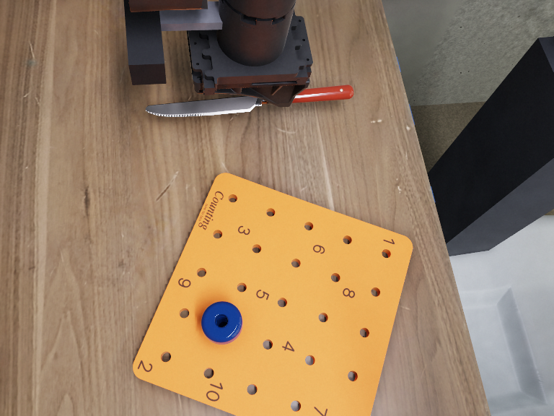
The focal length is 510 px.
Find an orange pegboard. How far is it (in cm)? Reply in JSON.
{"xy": [180, 335], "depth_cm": 44.4}
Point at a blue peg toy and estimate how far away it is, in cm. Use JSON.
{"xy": [213, 322], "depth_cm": 41.2}
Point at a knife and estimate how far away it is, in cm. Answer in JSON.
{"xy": [224, 105], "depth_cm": 51.1}
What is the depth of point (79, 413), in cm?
42.3
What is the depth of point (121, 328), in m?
0.452
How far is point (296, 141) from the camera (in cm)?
54.1
